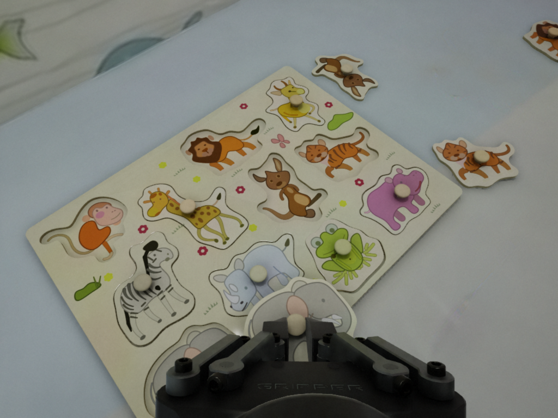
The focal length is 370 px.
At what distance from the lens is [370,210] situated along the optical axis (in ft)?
0.98

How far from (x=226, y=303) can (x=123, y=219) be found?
4.50 inches

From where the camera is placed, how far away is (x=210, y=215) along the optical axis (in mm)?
299

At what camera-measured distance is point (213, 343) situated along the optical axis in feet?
0.83

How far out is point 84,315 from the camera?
25.9cm

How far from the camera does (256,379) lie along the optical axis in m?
0.12

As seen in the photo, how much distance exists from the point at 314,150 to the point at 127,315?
204 millimetres

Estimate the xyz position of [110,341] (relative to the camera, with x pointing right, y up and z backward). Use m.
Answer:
(-0.114, -0.090, -0.250)

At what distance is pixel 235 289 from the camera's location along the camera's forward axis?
0.27 metres

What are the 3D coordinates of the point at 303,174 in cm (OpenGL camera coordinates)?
(2.1, 3.0, -31.9)

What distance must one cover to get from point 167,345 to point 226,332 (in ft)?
0.13

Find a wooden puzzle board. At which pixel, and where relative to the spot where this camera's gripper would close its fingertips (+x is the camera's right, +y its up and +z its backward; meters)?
[316, 157], offset (0.023, 0.116, -0.104)

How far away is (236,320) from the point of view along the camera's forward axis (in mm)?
257

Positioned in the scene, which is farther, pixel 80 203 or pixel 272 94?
pixel 272 94

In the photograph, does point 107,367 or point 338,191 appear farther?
point 338,191

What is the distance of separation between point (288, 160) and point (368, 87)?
0.13 metres

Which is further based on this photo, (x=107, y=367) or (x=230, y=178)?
(x=230, y=178)

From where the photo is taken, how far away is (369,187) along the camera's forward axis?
31.2 centimetres
